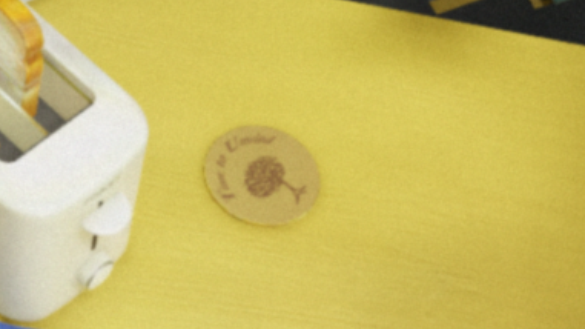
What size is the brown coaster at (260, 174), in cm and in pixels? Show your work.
Actual size ≈ 9.7 cm
Edges: (208, 149), (314, 202)
Size in the image = sqrt((314 - 208)^2 + (202 - 149)^2) = 119 px
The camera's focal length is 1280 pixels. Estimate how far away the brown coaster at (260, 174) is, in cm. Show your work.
Distance = focal length * actual size / size in the image = 1280 * 9.7 / 119 = 104.3 cm
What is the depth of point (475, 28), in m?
1.174
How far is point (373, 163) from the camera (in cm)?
108.0
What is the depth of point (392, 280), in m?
1.022
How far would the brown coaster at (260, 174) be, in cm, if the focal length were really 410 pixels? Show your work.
Distance = focal length * actual size / size in the image = 410 * 9.7 / 119 = 33.4 cm
